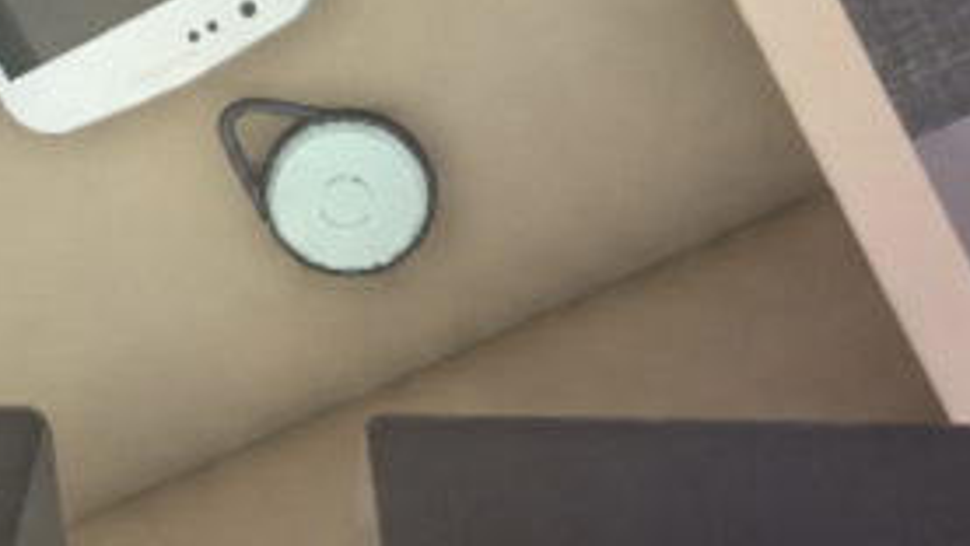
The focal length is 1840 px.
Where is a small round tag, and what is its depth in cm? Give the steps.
Position in the image: (344, 215)
Edge pixels: (238, 181), (437, 199)
Size in the image = √((437 - 238)² + (199 - 181)²) = 200 px
Physical size ≈ 3.8 cm
Distance from the camera = focal length × physical size / size in the image = 1840 × 3.8 / 200 = 35.0 cm
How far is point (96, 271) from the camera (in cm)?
36.3
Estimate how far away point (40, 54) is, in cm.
34.1
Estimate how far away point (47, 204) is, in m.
0.361
